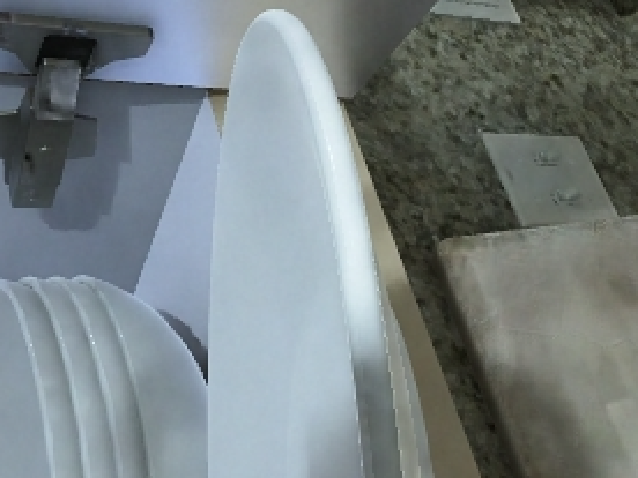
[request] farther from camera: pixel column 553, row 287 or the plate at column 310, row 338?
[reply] pixel column 553, row 287
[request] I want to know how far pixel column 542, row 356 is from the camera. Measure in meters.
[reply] 0.80 meters
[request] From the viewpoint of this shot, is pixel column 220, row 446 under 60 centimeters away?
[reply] yes
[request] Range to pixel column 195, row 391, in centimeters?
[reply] 43 centimeters
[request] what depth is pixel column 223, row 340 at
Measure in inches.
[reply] 12 inches
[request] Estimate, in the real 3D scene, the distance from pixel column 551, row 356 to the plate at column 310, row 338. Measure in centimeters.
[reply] 60 centimeters
